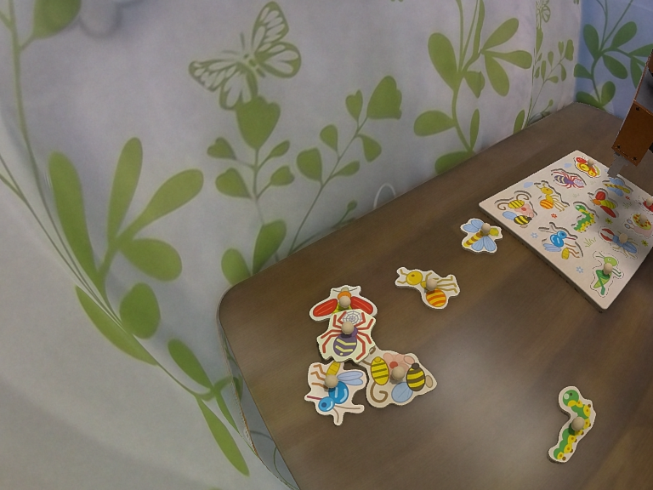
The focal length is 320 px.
> Is it the surface at x=449, y=94 or the surface at x=584, y=273 that's farther from the camera?
the surface at x=449, y=94
> From the camera, how far is the surface at x=400, y=155? In centimetres, please.
roughly 42.6 centimetres
> camera to the puzzle board located at x=551, y=197 distance pls
In centimetres, please.
roughly 39.1 centimetres
> Estimate the distance between the camera and the surface at x=219, y=327. In centimetres, please.
roughly 37.5 centimetres
> Give the range difference of the surface at x=145, y=148 relative to the surface at x=342, y=470. In centimetres, please.
roughly 3.8 centimetres
> How far back from the lens is the surface at x=463, y=210? In centimetres, please.
roughly 41.5 centimetres
